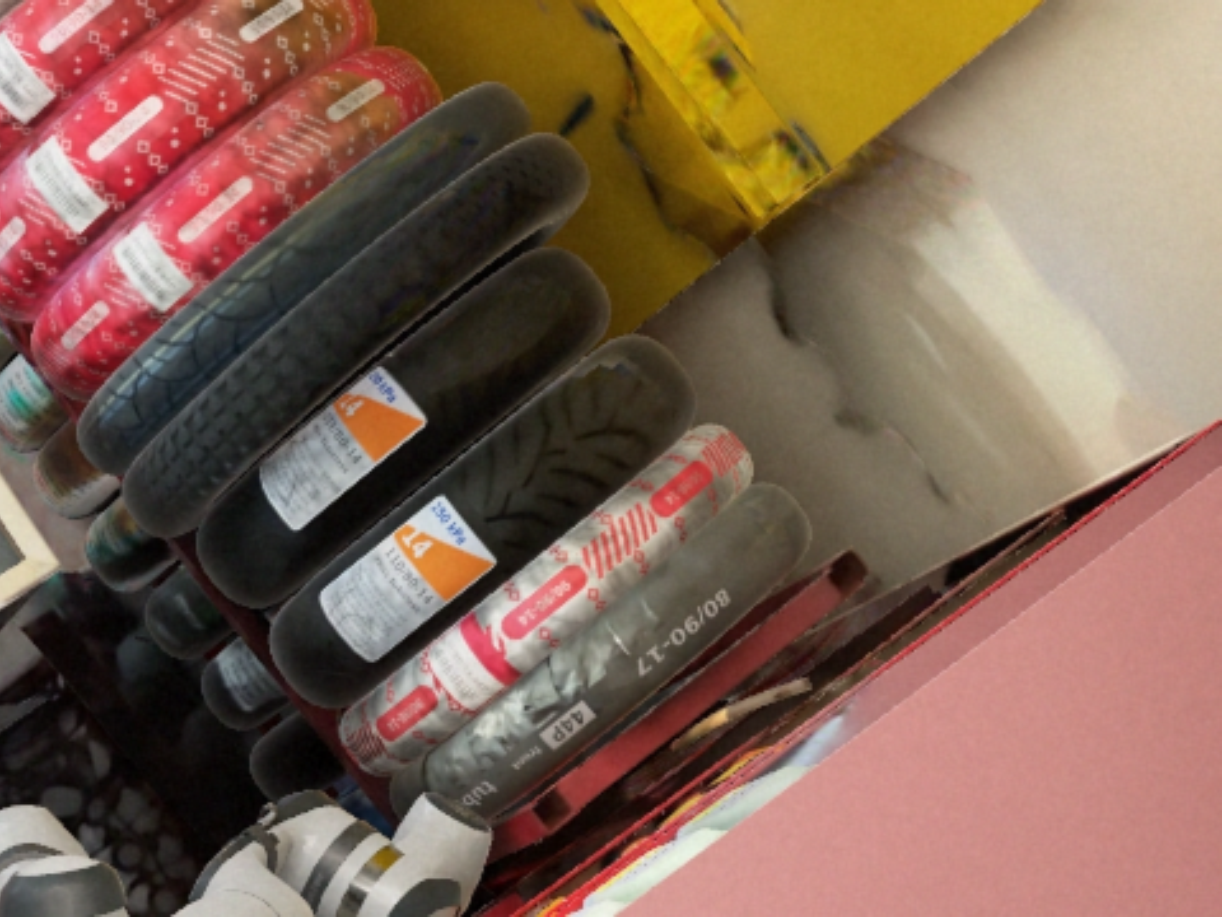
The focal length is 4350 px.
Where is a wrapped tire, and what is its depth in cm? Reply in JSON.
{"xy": [673, 515], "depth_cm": 432.0}
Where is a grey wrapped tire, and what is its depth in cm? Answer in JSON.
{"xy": [696, 582], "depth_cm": 429.2}
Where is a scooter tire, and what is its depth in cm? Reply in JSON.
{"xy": [505, 490], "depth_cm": 427.5}
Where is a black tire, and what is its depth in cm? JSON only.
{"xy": [421, 159], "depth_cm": 426.1}
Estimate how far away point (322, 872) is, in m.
3.82
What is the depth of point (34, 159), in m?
4.34
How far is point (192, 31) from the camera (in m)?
4.33
